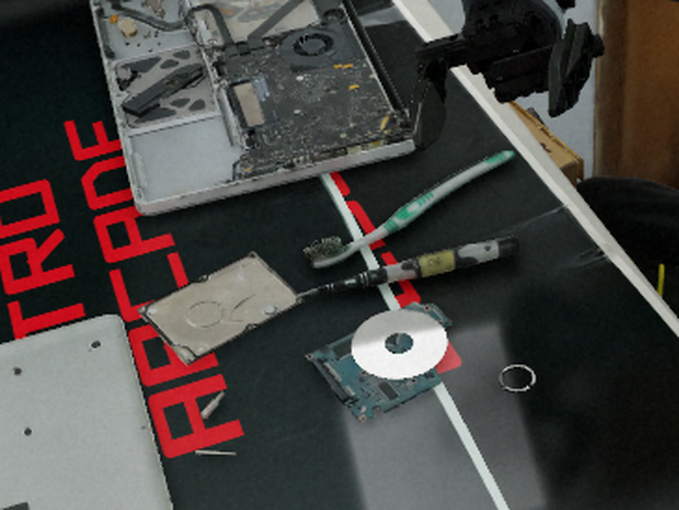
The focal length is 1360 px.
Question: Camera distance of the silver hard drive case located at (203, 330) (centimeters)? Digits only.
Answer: 95.0

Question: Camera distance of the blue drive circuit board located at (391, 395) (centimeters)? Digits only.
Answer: 88.3

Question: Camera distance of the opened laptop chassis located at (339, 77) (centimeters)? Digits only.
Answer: 113.0

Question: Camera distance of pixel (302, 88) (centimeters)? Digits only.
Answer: 112.4

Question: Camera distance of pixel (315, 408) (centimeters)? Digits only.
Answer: 88.6

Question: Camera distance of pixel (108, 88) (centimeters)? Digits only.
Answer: 116.2

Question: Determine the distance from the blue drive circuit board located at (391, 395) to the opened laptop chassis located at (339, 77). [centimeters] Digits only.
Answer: 34.5

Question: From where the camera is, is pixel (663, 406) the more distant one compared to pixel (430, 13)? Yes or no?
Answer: no

